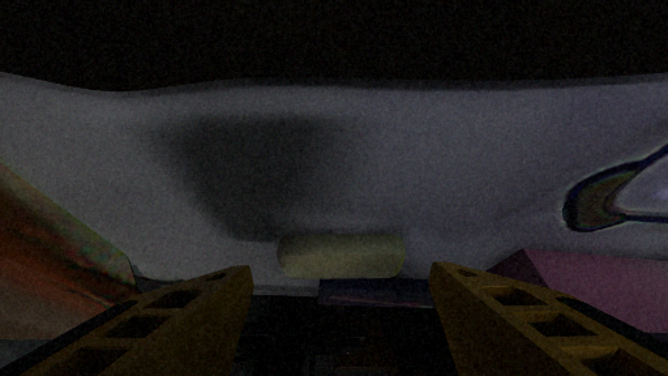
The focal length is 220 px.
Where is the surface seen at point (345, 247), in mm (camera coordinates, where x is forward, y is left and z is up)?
(95, -5, -26)

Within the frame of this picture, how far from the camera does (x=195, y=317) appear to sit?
0.192 ft

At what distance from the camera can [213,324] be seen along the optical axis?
0.066 meters

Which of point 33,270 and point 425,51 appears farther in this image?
point 33,270

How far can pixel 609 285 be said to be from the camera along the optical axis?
104 mm

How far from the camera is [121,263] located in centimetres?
12.3

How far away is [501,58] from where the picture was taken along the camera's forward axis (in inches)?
1.82

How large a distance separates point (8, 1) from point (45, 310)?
8.18 inches

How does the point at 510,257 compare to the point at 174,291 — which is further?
the point at 510,257

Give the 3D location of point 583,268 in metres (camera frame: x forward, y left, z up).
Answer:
(0.109, -0.126, -0.041)

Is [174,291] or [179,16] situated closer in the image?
[179,16]

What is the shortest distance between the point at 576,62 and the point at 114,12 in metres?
0.095

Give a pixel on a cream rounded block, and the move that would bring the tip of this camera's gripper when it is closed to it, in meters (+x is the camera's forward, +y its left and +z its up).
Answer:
[307,261], offset (0.006, 0.014, 0.003)

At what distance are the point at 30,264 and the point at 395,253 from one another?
0.522ft

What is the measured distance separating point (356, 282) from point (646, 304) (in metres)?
0.136

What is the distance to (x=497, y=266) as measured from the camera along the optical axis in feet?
0.410

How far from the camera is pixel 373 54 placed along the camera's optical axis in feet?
0.150

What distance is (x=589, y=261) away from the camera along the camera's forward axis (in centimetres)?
11.2
